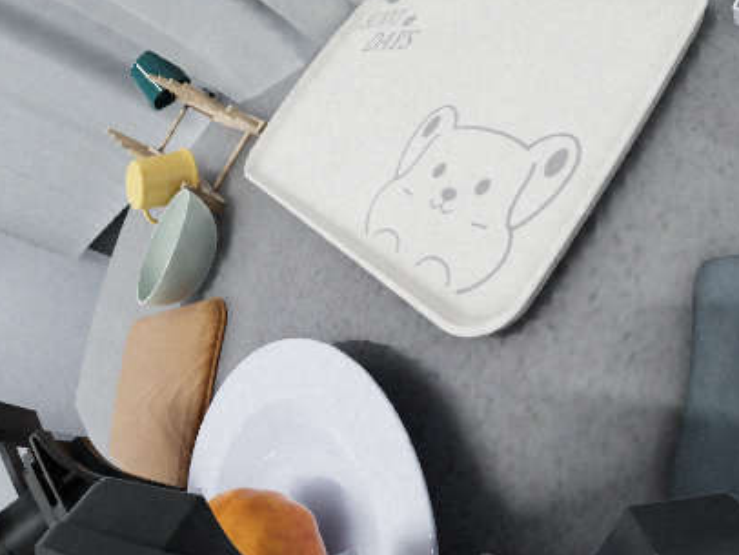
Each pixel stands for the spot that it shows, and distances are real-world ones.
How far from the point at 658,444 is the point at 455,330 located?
0.322 feet

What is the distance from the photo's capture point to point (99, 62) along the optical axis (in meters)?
0.651

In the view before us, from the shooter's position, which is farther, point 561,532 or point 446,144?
point 446,144

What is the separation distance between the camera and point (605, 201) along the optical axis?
0.172 meters

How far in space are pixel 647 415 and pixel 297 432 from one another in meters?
0.191

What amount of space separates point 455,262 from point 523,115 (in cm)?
9.5

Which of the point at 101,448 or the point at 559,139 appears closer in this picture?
the point at 559,139

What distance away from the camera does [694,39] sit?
0.162m

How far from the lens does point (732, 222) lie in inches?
5.00

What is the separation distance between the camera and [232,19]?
46.7 cm

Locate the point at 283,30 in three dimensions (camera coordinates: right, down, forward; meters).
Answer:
(-0.119, -0.322, 0.485)

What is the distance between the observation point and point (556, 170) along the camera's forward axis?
19.0 cm

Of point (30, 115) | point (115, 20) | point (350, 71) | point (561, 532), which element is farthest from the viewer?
point (30, 115)

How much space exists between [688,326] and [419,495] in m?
0.124

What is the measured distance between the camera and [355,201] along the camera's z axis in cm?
29.2

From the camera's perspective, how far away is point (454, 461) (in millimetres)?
178

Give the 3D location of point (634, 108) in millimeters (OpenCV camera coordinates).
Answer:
(125, -89, 170)
